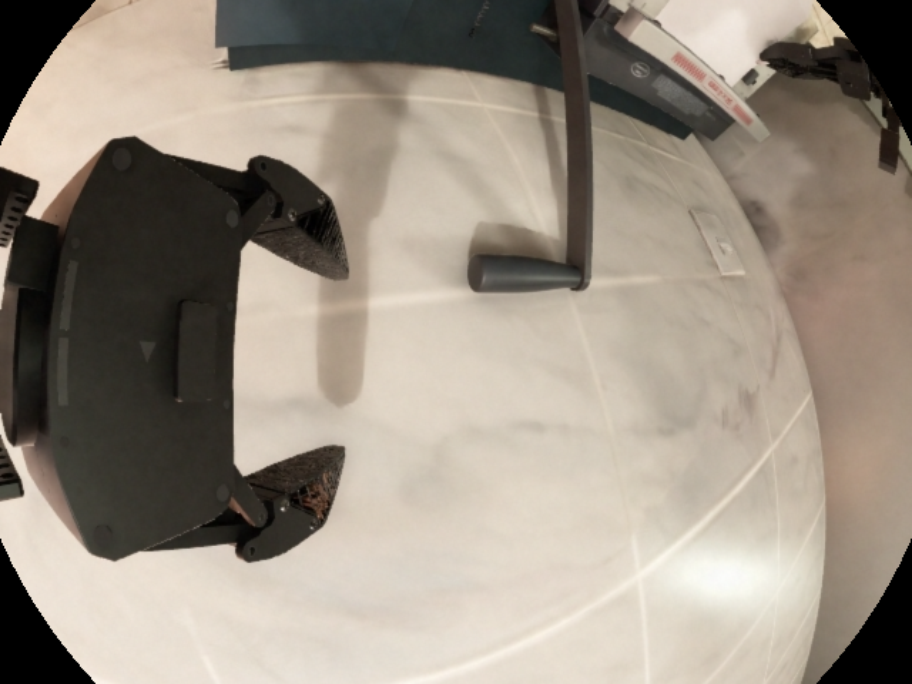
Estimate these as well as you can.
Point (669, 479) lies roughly 29 cm from the fingertips.
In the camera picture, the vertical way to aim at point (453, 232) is up.
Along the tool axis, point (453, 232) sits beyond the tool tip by 7 cm.
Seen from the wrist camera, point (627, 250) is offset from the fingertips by 23 cm to the right.
